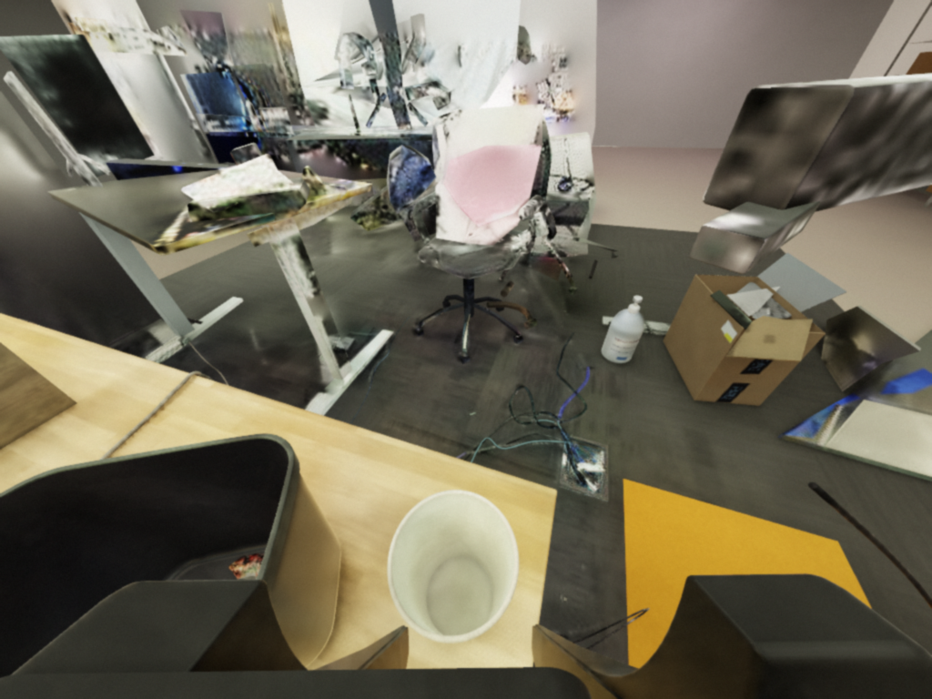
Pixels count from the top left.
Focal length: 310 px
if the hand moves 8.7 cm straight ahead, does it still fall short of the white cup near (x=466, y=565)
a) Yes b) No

a

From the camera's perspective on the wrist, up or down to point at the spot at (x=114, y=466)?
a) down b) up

b

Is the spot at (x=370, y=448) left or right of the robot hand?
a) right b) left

b

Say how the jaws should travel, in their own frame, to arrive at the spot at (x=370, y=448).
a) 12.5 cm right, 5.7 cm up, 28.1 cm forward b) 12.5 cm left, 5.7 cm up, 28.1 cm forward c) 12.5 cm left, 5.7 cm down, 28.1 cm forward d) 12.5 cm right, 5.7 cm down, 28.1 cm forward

c

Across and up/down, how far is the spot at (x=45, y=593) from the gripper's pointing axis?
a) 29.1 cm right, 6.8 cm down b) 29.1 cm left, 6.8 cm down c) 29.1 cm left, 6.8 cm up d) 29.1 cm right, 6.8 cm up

b

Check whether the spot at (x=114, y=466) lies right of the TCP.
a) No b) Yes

a

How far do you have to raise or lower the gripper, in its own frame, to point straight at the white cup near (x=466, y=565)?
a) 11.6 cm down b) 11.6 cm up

a

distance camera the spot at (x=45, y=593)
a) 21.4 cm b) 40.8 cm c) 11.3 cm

a

